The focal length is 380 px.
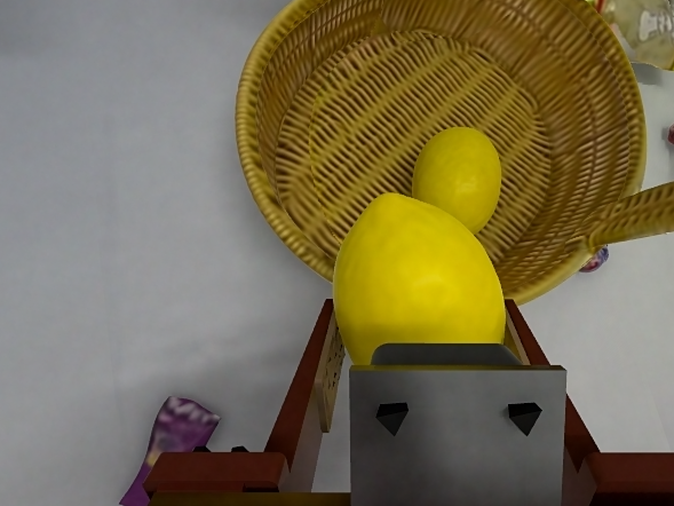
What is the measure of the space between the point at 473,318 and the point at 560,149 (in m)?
0.254

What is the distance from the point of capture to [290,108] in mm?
284

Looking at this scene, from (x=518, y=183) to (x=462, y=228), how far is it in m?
0.205

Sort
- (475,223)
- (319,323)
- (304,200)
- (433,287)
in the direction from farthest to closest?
(304,200) → (475,223) → (319,323) → (433,287)

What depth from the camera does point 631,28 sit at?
0.969 feet

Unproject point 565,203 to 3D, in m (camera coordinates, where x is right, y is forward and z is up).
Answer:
(0.174, 0.262, 0.038)

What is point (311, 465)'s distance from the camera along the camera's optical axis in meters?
0.101

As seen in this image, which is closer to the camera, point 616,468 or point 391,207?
point 616,468

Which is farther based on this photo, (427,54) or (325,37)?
(427,54)

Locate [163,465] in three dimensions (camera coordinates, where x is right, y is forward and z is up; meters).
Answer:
(-0.033, 0.079, -0.042)

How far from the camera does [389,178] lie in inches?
10.83

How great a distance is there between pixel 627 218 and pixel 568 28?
181mm

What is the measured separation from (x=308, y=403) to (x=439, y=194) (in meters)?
0.160

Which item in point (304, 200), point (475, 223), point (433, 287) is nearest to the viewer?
point (433, 287)

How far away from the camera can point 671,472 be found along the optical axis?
6.1 cm

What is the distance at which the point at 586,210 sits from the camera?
0.241m

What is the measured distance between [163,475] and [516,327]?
100 mm

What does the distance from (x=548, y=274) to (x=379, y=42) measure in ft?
0.738

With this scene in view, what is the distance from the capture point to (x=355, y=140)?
281 millimetres

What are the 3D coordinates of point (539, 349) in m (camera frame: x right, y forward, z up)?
(0.061, 0.103, -0.029)

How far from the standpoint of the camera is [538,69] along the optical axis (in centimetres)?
29.5

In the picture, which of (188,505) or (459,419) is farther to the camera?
(188,505)

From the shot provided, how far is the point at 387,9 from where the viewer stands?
296mm
